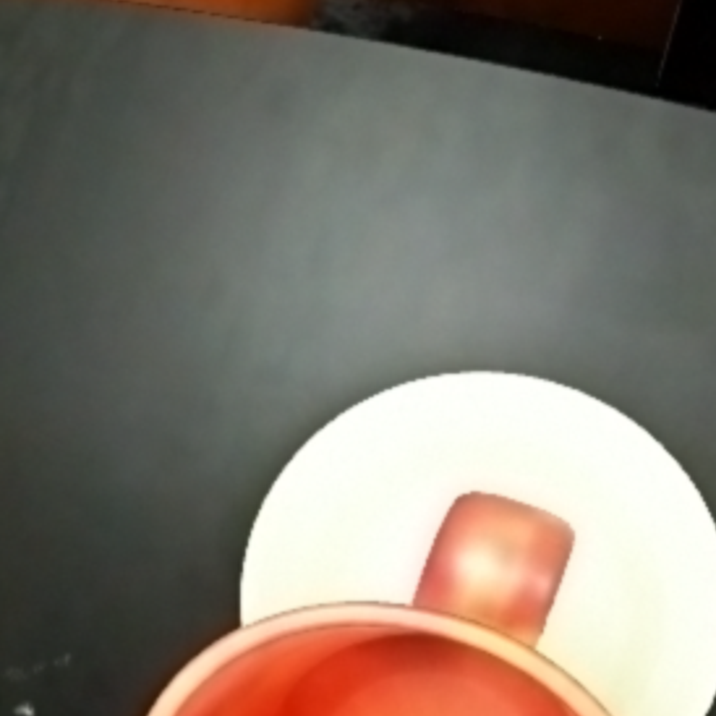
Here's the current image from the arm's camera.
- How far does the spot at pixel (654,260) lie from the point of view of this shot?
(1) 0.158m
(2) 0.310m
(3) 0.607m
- 1
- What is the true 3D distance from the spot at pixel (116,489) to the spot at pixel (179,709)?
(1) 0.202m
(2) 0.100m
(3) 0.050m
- 2
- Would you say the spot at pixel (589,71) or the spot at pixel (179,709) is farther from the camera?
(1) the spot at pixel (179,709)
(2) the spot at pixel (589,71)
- 2
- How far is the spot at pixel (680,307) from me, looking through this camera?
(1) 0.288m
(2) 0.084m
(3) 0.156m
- 3
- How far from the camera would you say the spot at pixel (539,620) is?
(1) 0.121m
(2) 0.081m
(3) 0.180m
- 2
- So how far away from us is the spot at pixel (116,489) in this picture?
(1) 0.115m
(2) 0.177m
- 2
